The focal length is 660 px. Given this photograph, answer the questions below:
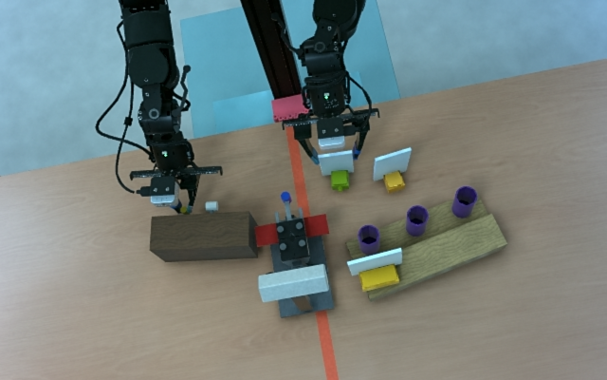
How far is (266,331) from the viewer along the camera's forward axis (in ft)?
3.819

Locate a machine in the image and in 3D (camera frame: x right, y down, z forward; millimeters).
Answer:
[286,284], at (-25, 142, 987)

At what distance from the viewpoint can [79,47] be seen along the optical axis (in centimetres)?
231.1

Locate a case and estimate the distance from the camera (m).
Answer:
(239, 226), 1.139 m

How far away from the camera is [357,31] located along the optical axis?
1.587 meters

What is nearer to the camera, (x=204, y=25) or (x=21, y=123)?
(x=204, y=25)

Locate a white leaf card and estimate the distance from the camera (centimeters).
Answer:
[330, 162], 118.8 centimeters

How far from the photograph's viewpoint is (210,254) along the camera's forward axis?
117.6cm

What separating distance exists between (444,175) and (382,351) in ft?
1.121

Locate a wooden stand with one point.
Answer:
(454, 243)

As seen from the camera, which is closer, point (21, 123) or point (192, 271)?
point (192, 271)

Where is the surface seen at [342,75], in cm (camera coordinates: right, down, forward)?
(6.4, -18.5, 106.4)

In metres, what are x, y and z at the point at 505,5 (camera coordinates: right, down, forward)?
(0.669, -0.609, 2.170)

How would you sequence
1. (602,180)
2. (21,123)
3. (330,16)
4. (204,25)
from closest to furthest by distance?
1. (330,16)
2. (602,180)
3. (204,25)
4. (21,123)

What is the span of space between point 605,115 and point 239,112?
720 millimetres

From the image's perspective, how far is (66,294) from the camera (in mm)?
1230

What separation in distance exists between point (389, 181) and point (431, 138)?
0.127m

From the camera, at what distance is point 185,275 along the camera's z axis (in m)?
1.215

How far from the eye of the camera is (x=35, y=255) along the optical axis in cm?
126.4

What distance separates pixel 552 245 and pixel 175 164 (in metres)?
0.674

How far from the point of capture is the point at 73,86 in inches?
88.94
